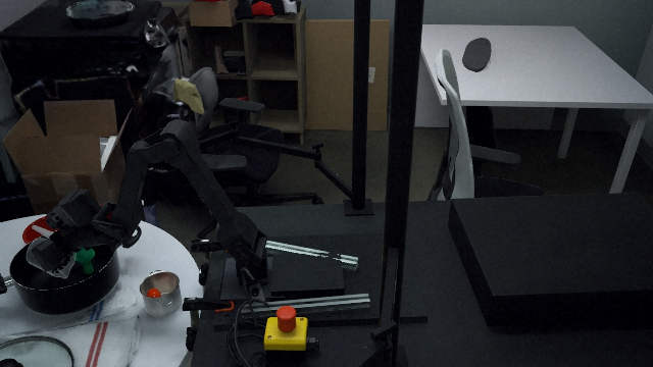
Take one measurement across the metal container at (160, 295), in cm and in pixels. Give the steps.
Real size ≈ 11.8 cm
Edge pixels: (157, 270), (164, 316)
Apparent size = sqrt((164 - 157)^2 + (316 - 270)^2) = 47 px
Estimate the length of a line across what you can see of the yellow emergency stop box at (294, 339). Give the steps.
Real size ≈ 11.2 cm
Edge pixels: (264, 339), (319, 339)
Apparent size = 319 - 264 = 55 px
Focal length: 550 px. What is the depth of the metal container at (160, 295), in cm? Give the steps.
Depth = focal length * real size / apparent size = 550 * 11.8 / 47 = 138.1 cm
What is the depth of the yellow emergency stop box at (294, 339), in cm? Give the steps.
Depth = focal length * real size / apparent size = 550 * 11.2 / 55 = 112.0 cm
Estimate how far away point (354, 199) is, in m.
1.496
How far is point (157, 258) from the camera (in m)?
1.513
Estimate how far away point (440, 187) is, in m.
2.196
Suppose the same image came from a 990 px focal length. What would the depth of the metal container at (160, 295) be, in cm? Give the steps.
Depth = focal length * real size / apparent size = 990 * 11.8 / 47 = 248.6 cm
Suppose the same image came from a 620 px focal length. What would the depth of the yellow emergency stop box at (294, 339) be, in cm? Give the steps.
Depth = focal length * real size / apparent size = 620 * 11.2 / 55 = 126.3 cm
